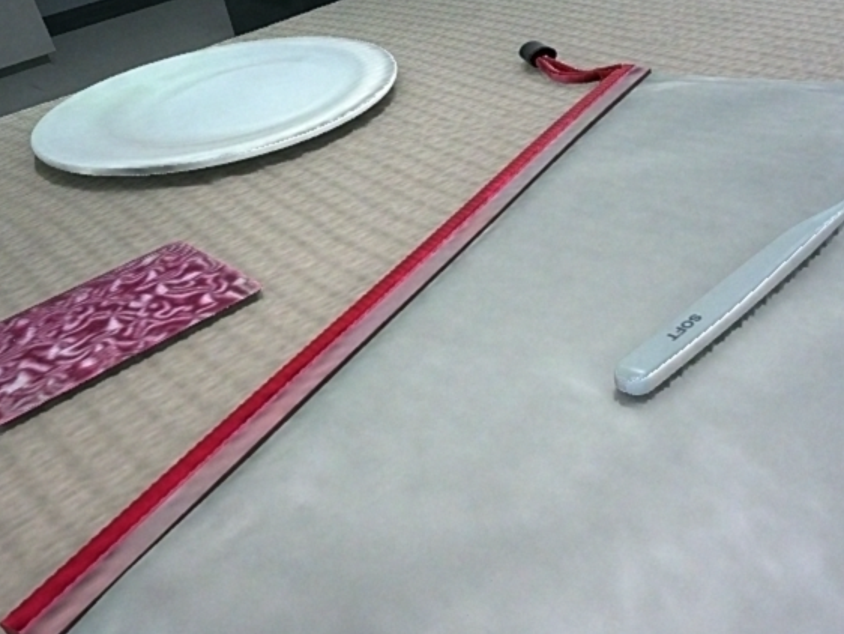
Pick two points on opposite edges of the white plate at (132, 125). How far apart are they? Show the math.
Physical size ≈ 16.8 cm
Edge pixels: (31, 147), (396, 65)
Size in the image = sqrt((396 - 31)^2 + (147 - 65)^2) = 374 px
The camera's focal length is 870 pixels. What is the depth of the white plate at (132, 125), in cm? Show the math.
Distance from the camera = focal length * physical size / size in the image = 870 * 16.8 / 374 = 39.1 cm
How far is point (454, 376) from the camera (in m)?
0.226
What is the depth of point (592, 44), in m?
0.436
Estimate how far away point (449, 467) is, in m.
0.199
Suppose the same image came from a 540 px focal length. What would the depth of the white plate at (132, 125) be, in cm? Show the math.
Distance from the camera = focal length * physical size / size in the image = 540 * 16.8 / 374 = 24.3 cm
